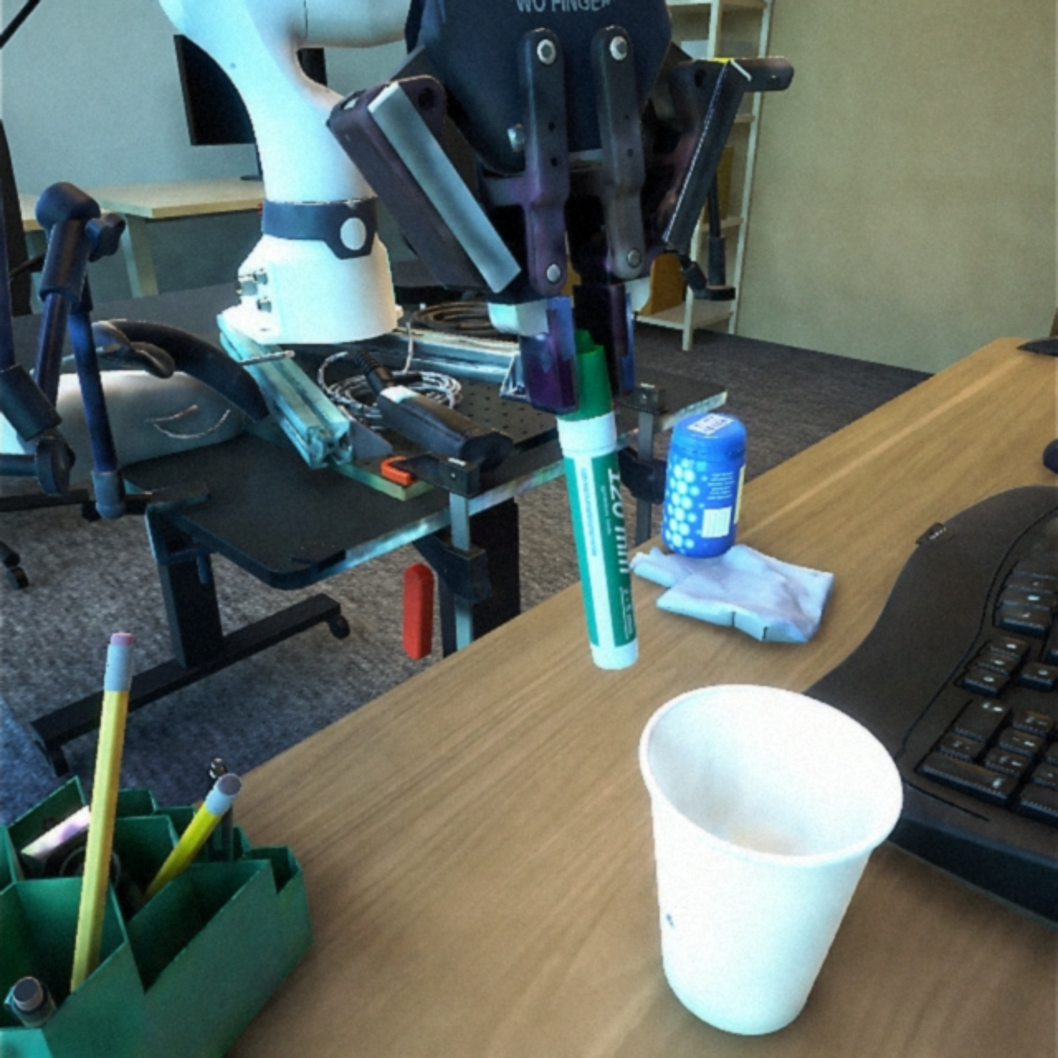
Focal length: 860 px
The headset at (184, 415) to the green marker at (605, 521), how far? Tell me briefly.
Answer:
Around 632 mm.
The yellow pencil at (95, 891) to the cloth at (756, 594), how far? Tell me briefly.
Answer:
Around 435 mm.
The blue gum bottle at (690, 508) to the paper cup at (743, 772), how far? Tell me briefly.
Answer:
Around 304 mm.
To grasp the blue gum bottle, what opening width is needed? Tell me briefly.
Answer:
About 55 mm, judging by the image.
I'm curious how wide the paper cup is. Tell me briefly.
Answer:
Maybe 72 mm.
